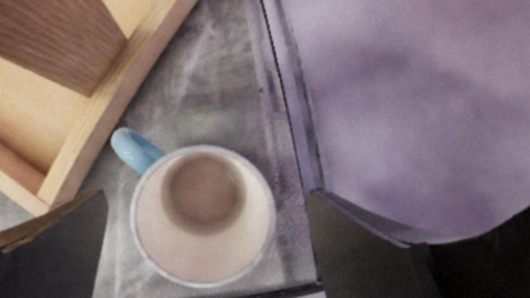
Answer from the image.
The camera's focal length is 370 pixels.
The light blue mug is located 5.7 inches from the end effector's fingertips.
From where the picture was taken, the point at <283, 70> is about 11.8 inches away.
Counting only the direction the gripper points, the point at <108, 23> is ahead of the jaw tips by 3.8 inches.
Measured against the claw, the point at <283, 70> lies right.
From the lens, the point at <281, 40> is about 11.7 inches away.
